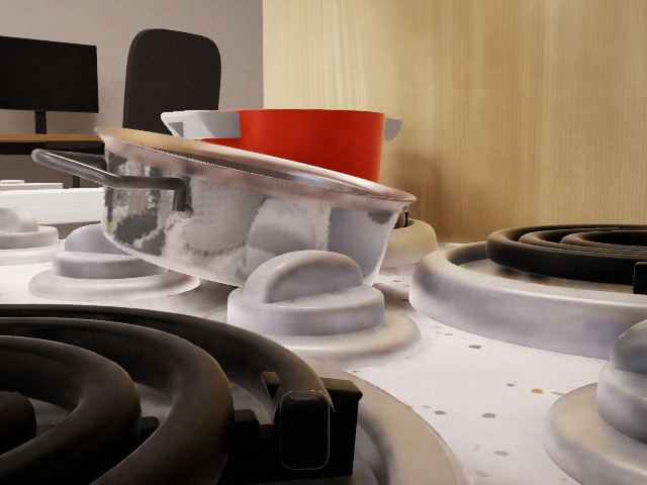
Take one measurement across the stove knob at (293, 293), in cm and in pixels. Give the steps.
True size ≈ 3.5 cm
Opposite edges: (230, 293), (381, 293)
Size in pixels = 381 - 230 = 151 px
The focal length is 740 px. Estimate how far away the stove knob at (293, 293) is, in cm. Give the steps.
Depth = focal length · true size / size in pixels = 740 · 3.5 / 151 = 17.2 cm
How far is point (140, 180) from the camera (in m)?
0.173
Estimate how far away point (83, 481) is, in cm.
6.5
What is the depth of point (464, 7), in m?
0.350
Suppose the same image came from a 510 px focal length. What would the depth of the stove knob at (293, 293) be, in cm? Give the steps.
Depth = focal length · true size / size in pixels = 510 · 3.5 / 151 = 11.8 cm
